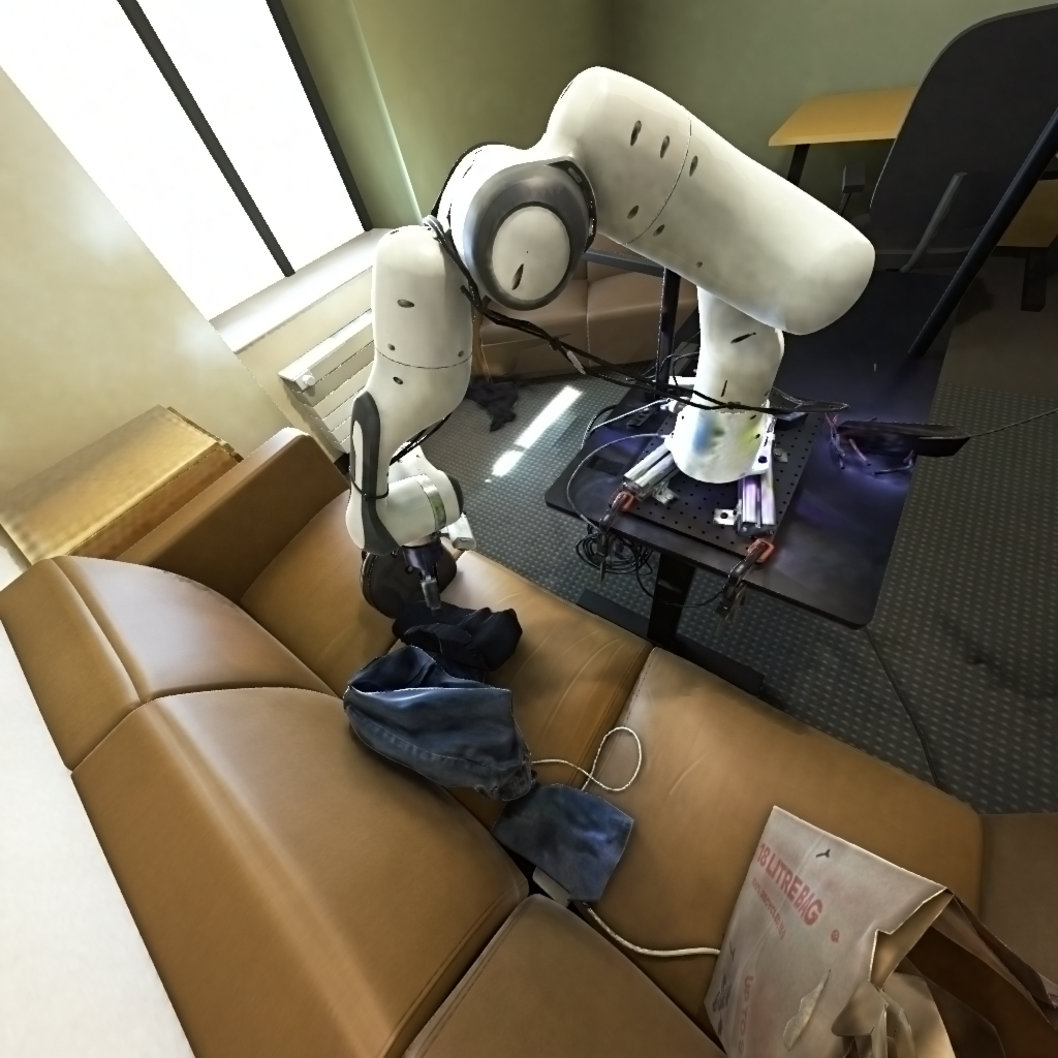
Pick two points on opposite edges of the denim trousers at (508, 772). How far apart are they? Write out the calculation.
Actual size ≈ 56.1 cm
Edge pixels: (368, 664), (619, 858)
Size in pixels = √((619 − 368)² + (858 − 664)²) = 317 px
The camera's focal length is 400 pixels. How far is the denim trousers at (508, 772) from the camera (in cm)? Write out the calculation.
Depth = focal length × actual size ÷ size in pixels = 400 × 56.1 ÷ 317 = 70.8 cm
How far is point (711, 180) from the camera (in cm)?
36.9
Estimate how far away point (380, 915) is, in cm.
45.5
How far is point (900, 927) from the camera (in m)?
0.362
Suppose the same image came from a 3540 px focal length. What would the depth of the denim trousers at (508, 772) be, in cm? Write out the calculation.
Depth = focal length × actual size ÷ size in pixels = 3540 × 56.1 ÷ 317 = 626.5 cm
